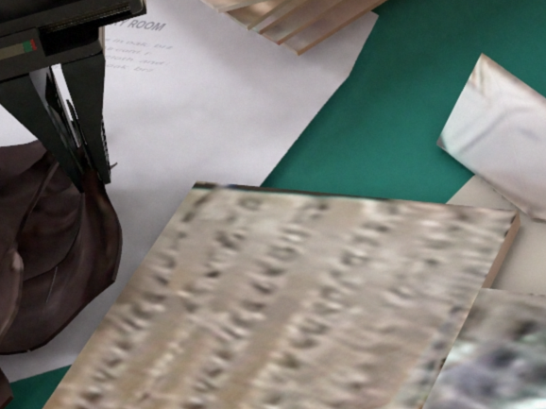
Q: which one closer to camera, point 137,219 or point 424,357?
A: Point 424,357
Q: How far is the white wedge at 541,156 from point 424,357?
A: 130 millimetres
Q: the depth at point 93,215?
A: 861 millimetres
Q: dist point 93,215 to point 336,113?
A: 166 millimetres
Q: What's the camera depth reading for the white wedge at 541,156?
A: 864 millimetres
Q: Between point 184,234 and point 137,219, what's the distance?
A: 42 millimetres
